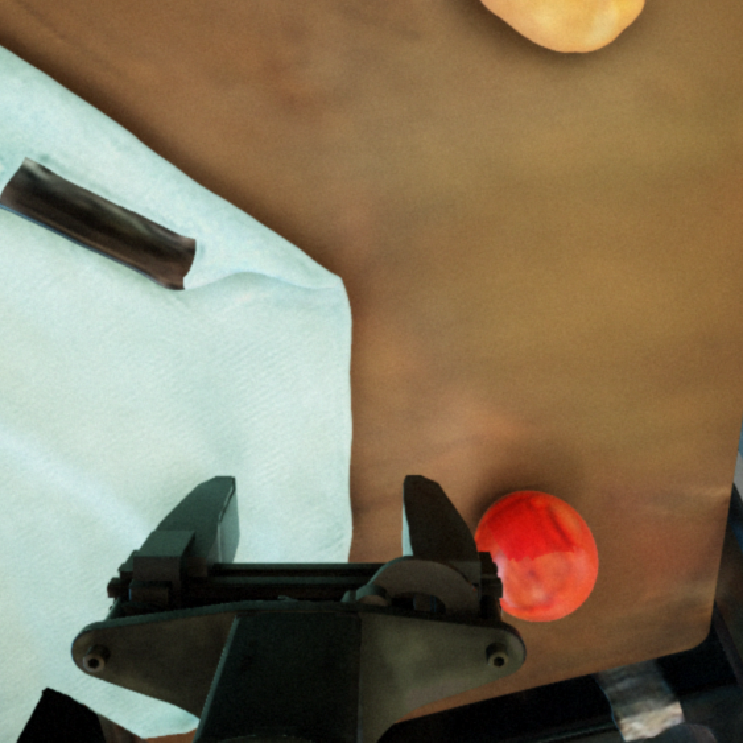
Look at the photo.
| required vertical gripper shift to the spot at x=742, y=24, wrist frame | 15 cm up |
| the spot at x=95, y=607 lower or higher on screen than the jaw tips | lower |
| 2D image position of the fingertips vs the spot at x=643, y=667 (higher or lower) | higher |
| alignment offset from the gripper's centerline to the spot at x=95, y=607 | 9 cm left, 5 cm down |
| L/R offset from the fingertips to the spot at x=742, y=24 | 13 cm right |
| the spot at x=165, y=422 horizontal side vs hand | left |
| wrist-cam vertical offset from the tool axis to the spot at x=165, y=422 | 3 cm up |
